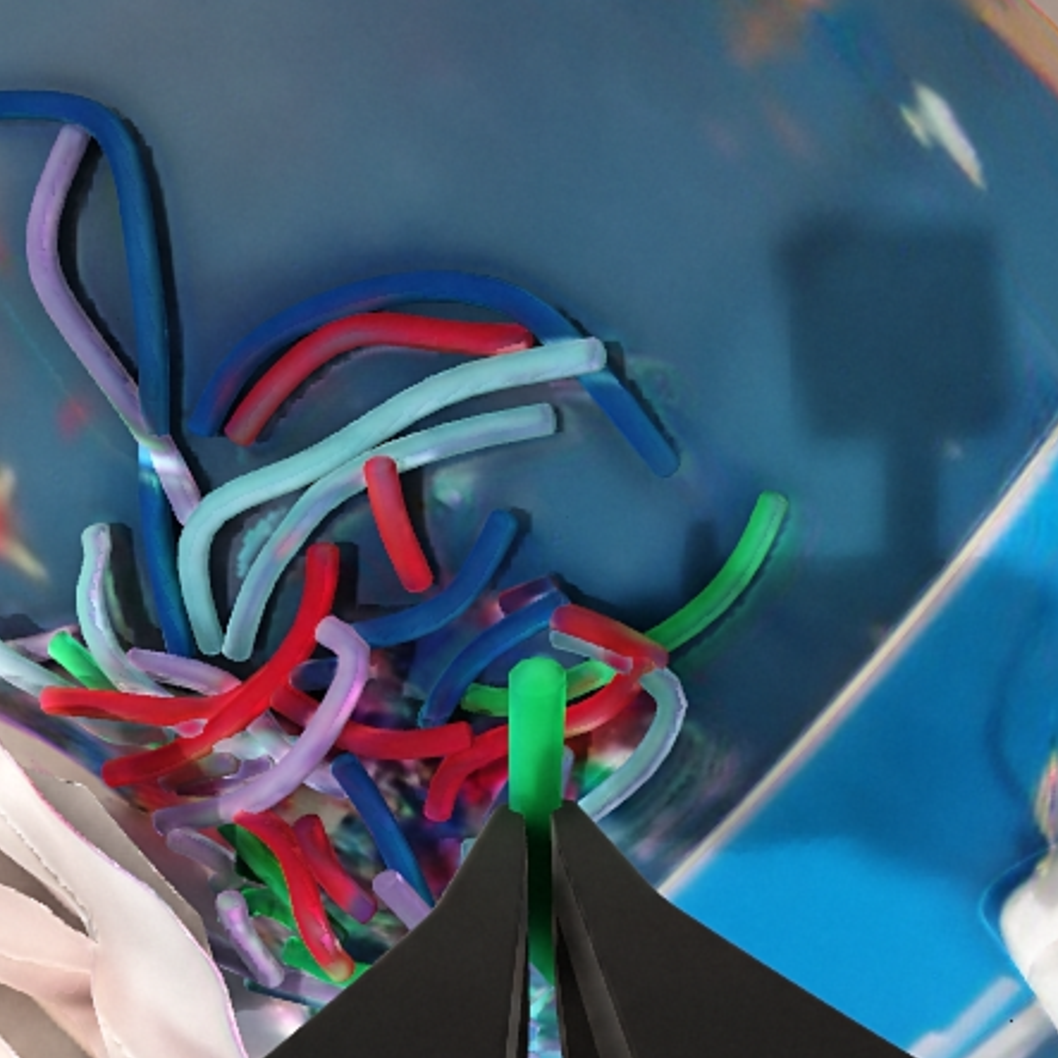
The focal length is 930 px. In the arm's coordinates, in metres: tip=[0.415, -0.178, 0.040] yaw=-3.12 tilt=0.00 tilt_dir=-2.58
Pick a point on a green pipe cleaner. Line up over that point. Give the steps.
Green pipe cleaner: pixel (748, 562)
Spot straight below the gripper: (515, 560)
Error right in the image ≈ 0.049 m
Error up in the image ≈ 0.000 m
Image right, in the arm's axes = (cos(yaw), sin(yaw)) = (cos(-3.12), sin(-3.12)) = (-1.000, -0.022)
Image up, in the arm's axes = (-sin(yaw), cos(yaw)) = (0.022, -1.000)
Move = error right · image right + error up · image up = 0.049 · (-1.000, -0.022) + 0.000 · (0.022, -1.000) = (-0.049, -0.001) m
New position = tip + move = (0.415, -0.178) + (-0.049, -0.001) = (0.366, -0.179) m
Distance to move = √((-0.049)² + (-0.001)²) = 0.049 m
Lined up before the move (within 0.02 m)? 0.049 ≥ 0.02, so no
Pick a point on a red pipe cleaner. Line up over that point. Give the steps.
Red pipe cleaner: pixel (280, 378)
Spot straight below the gripper: (515, 560)
Error right in the image ≈ -0.043 m
Error up in the image ≈ 0.043 m
Image right, in the arm's axes = (cos(yaw), sin(yaw)) = (cos(-3.12), sin(-3.12)) = (-1.000, -0.022)
Image up, in the arm's axes = (-sin(yaw), cos(yaw)) = (0.022, -1.000)
Move = error right · image right + error up · image up = -0.043 · (-1.000, -0.022) + 0.043 · (0.022, -1.000) = (0.044, -0.042) m
New position = tip + move = (0.415, -0.178) + (0.044, -0.042) = (0.459, -0.220) m
Distance to move = √(0.044² + (-0.042)²) = 0.061 m
Lined up before the move (within 0.02 m)? 0.061 ≥ 0.02, so no
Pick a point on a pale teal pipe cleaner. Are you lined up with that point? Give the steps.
Pale teal pipe cleaner: pixel (242, 638)
Spot straight below the gripper: (515, 560)
Error right in the image ≈ -0.059 m
Error up in the image ≈ -0.013 m
Image right, in the arm's axes = (cos(yaw), sin(yaw)) = (cos(-3.12), sin(-3.12)) = (-1.000, -0.022)
Image up, in the arm's axes = (-sin(yaw), cos(yaw)) = (0.022, -1.000)
Move = error right · image right + error up · image up = -0.059 · (-1.000, -0.022) + (-0.013) · (0.022, -1.000) = (0.059, 0.014) m
New position = tip + move = (0.415, -0.178) + (0.059, 0.014) = (0.474, -0.164) m
Distance to move = √(0.059² + 0.014²) = 0.061 m
Lined up (within 0.02 m)? 0.061 ≥ 0.02, so no
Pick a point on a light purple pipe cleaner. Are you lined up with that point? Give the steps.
Light purple pipe cleaner: pixel (48, 199)
Spot straight below the gripper: (515, 560)
Error right in the image ≈ -0.087 m
Error up in the image ≈ 0.083 m
Image right, in the arm's axes = (cos(yaw), sin(yaw)) = (cos(-3.12), sin(-3.12)) = (-1.000, -0.022)
Image up, in the arm's axes = (-sin(yaw), cos(yaw)) = (0.022, -1.000)
Move = error right · image right + error up · image up = -0.087 · (-1.000, -0.022) + 0.083 · (0.022, -1.000) = (0.089, -0.081) m
New position = tip + move = (0.415, -0.178) + (0.089, -0.081) = (0.504, -0.259) m
Distance to move = √(0.089² + (-0.081)²) = 0.120 m
Lined up (within 0.02 m)? 0.120 ≥ 0.02, so no
